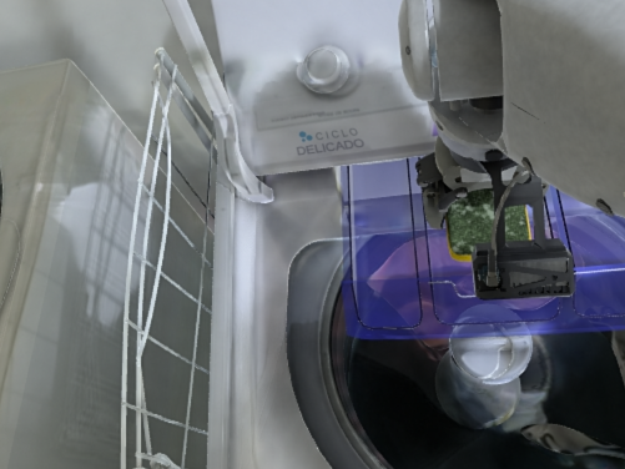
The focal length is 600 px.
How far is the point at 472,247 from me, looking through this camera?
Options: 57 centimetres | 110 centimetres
57 centimetres
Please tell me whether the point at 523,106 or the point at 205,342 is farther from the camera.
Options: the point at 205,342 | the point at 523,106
the point at 205,342
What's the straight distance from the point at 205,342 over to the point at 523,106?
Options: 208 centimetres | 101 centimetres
101 centimetres
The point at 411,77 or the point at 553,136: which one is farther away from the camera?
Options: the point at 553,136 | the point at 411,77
the point at 411,77
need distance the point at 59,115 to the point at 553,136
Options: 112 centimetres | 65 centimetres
65 centimetres
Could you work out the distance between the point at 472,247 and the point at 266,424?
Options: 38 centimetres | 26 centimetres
26 centimetres
